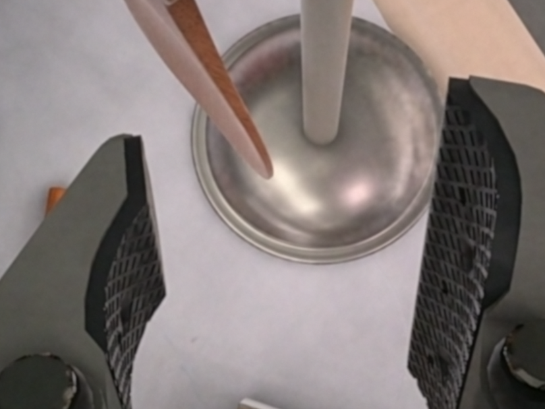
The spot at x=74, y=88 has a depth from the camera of 519 mm.
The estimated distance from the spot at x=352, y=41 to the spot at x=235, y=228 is 129 mm.
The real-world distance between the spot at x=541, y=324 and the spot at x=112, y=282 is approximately 52 mm.
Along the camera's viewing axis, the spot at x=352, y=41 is 510 mm out.
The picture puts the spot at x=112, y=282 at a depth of 107 mm.
